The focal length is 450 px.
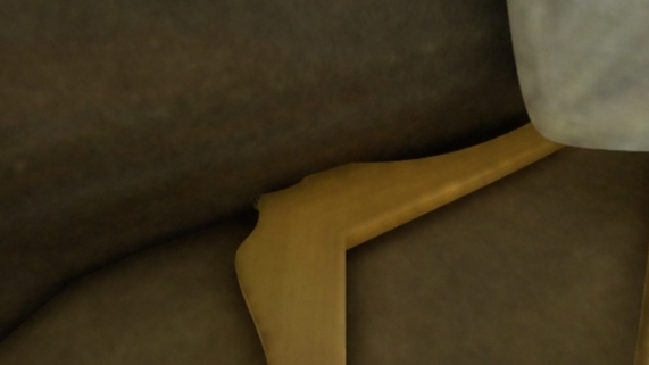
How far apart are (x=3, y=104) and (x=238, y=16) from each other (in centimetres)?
6.5

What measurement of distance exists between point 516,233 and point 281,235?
10.5 centimetres

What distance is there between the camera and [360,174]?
199mm

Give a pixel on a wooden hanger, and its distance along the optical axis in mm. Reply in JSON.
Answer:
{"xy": [285, 310], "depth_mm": 147}

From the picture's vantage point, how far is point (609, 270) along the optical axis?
187 millimetres

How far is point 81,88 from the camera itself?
121 millimetres

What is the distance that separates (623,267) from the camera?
18.8cm

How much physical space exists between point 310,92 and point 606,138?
0.344 ft

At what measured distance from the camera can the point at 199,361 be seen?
0.511 feet

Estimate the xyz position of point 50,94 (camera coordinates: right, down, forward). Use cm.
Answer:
(-7.1, -2.2, 11.8)

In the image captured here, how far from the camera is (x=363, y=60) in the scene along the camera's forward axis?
0.154 m

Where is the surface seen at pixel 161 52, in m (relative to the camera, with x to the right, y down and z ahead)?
(-0.045, -0.035, 0.126)

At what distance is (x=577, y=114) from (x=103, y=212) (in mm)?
164

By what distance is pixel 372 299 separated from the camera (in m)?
0.171

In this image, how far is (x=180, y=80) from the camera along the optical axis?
0.130m
